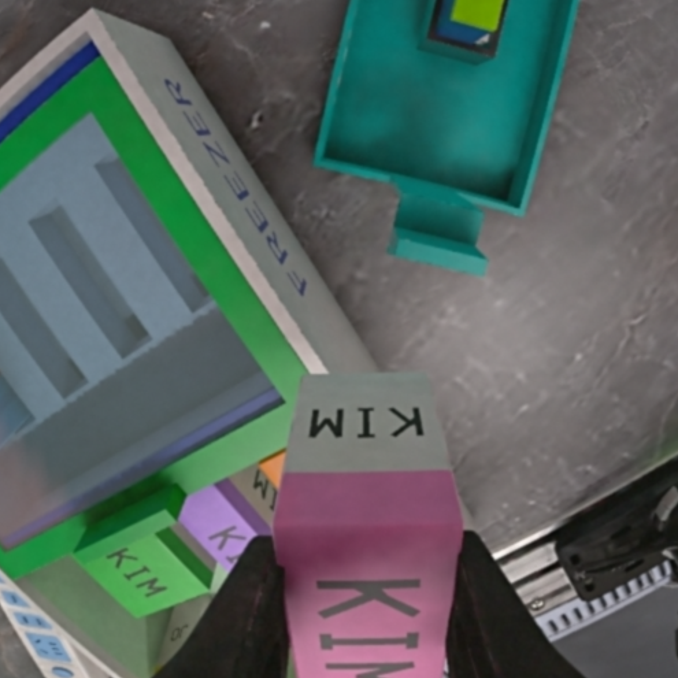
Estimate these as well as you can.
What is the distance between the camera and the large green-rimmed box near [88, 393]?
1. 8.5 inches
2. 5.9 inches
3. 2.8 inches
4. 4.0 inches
1
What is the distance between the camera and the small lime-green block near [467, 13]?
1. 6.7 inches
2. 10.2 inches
1
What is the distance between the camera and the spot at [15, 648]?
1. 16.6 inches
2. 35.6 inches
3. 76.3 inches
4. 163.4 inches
1
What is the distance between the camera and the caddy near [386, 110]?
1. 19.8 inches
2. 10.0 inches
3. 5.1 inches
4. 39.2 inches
2
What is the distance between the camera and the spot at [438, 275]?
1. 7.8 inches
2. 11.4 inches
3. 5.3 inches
2
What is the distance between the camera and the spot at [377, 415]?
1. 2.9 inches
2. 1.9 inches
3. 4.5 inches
3
